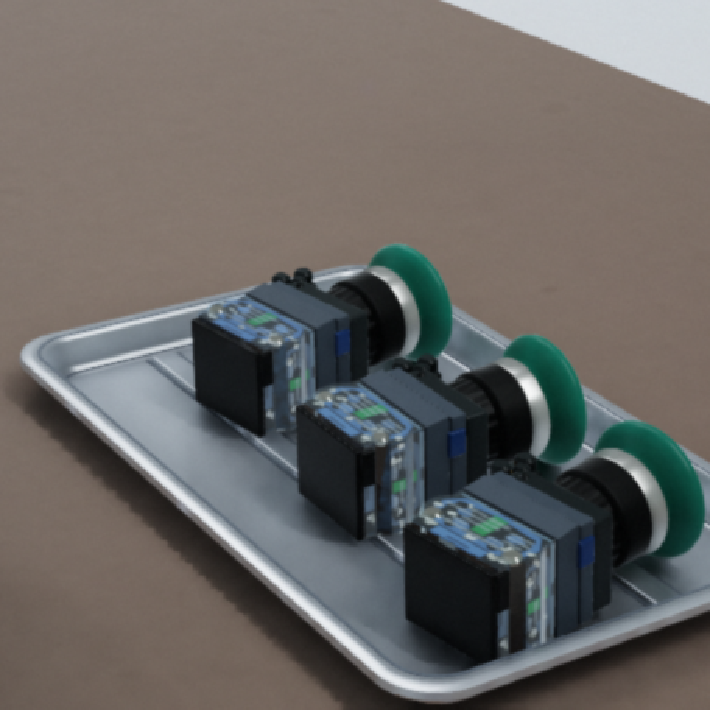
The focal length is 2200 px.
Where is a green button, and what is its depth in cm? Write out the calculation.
Pixel: (383, 321)
Opposite edges: (194, 391), (443, 282)
Apparent size = √((443 - 194)² + (391 - 282)²) = 272 px
Physical size ≈ 8.6 cm
Distance from the camera = focal length · physical size / apparent size = 2200 · 8.6 / 272 = 69.6 cm
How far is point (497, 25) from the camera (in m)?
1.082
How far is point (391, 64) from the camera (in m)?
1.022
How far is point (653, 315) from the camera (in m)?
0.767
